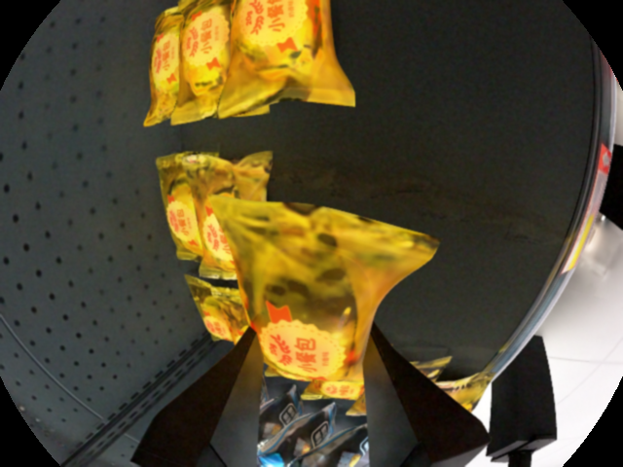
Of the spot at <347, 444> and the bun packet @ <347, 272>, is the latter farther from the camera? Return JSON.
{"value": false}
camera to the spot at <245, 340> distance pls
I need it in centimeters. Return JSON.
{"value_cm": 8.7}
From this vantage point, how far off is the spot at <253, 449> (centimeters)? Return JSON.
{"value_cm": 7.1}
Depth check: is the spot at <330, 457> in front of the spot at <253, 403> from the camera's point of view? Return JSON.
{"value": false}
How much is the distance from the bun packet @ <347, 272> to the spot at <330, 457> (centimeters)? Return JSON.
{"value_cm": 33.1}
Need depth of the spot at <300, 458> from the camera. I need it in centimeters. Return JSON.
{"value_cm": 22.4}
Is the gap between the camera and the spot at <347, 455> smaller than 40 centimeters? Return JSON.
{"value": true}
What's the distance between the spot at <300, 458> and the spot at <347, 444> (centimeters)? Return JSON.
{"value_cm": 7.0}
